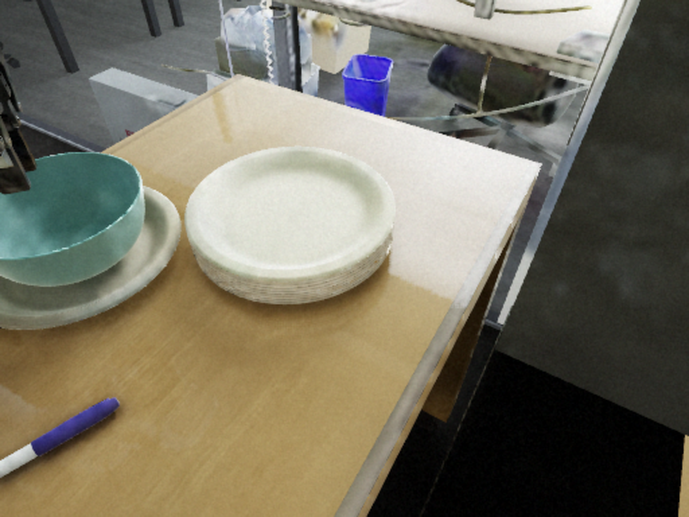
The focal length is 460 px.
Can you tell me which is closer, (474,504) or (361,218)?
(361,218)

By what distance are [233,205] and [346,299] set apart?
0.170m

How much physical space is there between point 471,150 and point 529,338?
2.568 ft

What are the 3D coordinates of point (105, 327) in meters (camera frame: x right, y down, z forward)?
(-0.229, 0.066, 0.444)

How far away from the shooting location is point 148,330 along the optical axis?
442mm

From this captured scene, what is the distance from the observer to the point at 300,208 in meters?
0.518

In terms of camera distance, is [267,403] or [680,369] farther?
[680,369]

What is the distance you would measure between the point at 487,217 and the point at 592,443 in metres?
0.927

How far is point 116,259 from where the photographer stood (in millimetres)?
463

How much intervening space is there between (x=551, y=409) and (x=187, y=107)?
114.5 centimetres

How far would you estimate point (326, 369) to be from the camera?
16.25 inches

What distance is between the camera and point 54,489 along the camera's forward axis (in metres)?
0.342

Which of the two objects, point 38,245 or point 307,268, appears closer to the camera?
point 307,268

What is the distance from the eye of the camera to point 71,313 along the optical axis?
43.0 centimetres

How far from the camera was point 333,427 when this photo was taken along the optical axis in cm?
37.6

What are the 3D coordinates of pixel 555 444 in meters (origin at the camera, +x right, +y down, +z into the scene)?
(0.533, 0.472, 1.173)

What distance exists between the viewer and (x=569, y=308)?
3.713ft
